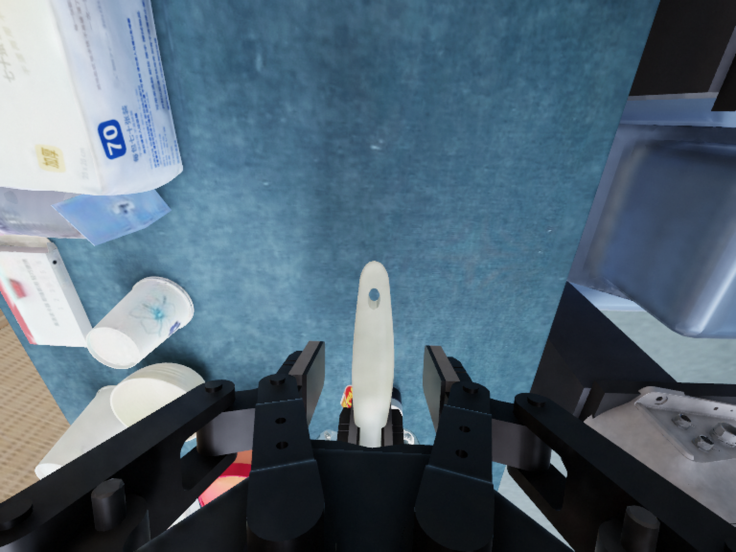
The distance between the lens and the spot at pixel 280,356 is 447 millimetres.
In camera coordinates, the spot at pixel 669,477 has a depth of 368 millimetres.
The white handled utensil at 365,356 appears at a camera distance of 176 millimetres.
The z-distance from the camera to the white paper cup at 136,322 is 338 millimetres.
